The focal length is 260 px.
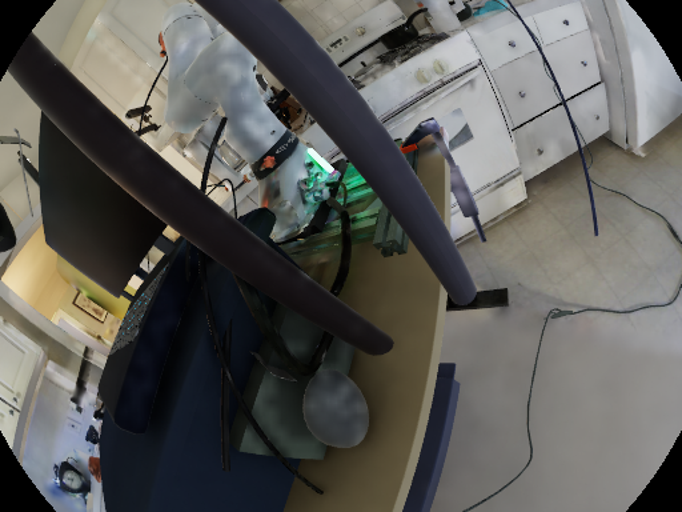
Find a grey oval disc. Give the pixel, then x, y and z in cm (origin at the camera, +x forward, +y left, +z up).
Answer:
(331, 396), at (19.3, 0.8, -11.4)

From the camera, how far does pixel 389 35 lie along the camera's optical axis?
0.861 meters

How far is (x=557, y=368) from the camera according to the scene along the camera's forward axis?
684 mm

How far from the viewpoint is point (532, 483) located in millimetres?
490

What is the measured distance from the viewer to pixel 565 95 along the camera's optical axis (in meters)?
0.768

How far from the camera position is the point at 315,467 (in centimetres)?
25.0

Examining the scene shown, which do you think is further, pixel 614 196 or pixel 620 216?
pixel 614 196

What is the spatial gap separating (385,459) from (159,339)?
0.815ft

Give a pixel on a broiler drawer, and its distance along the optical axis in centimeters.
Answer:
(497, 192), 109.1 centimeters

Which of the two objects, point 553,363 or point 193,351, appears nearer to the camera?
point 193,351

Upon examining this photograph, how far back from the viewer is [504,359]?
85.4 cm

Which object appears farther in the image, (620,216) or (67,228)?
(620,216)

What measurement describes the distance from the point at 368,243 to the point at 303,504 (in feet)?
1.321

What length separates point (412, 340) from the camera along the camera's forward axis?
285 millimetres

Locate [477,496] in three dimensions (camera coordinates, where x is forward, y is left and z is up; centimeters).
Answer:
(57.8, -49.6, -87.3)

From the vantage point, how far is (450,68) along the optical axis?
719mm

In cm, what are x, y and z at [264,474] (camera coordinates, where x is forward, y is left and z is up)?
(22.0, 8.7, -24.9)

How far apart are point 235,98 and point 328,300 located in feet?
1.354

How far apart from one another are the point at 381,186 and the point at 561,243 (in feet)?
4.076
